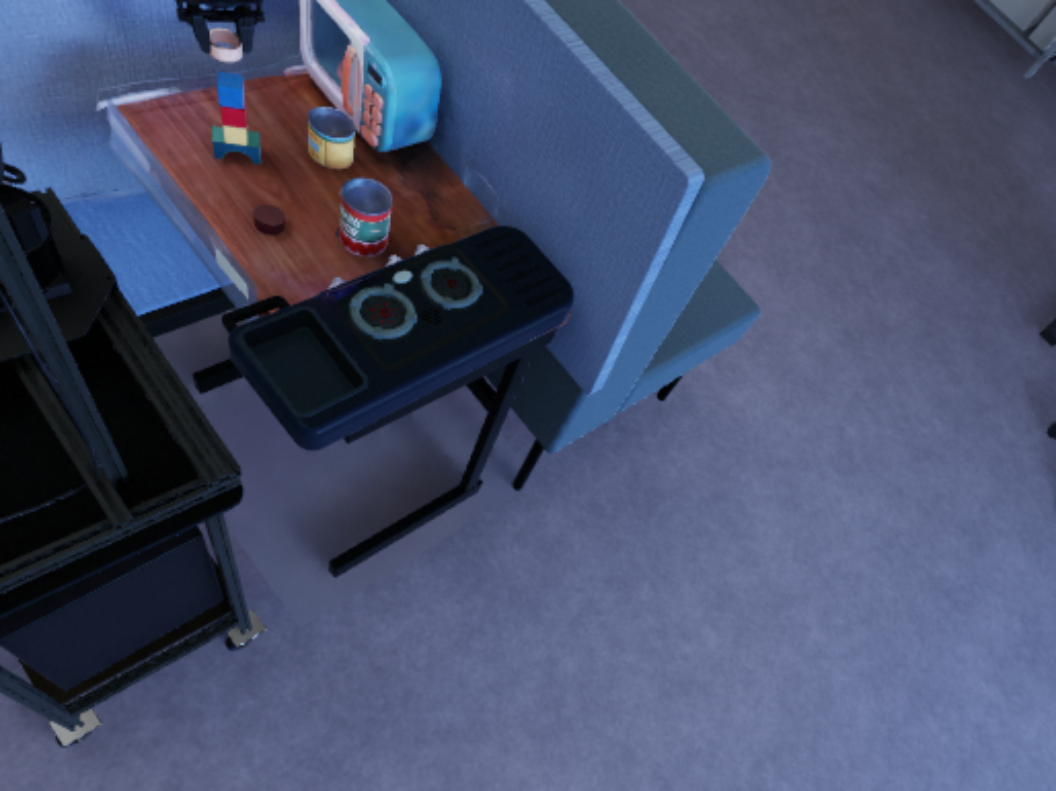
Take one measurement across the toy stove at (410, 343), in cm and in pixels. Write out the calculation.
True size ≈ 18.5 cm
Endpoints: (375, 271), (434, 390)
Apparent size = √((434 - 375)² + (390 - 271)²) = 133 px
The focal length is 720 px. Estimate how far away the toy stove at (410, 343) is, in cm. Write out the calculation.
Depth = focal length × true size / apparent size = 720 × 18.5 / 133 = 100.2 cm
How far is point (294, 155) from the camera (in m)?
1.079
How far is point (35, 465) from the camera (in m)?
0.804
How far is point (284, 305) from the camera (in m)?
0.922
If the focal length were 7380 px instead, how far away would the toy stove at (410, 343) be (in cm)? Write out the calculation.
Depth = focal length × true size / apparent size = 7380 × 18.5 / 133 = 1026.5 cm
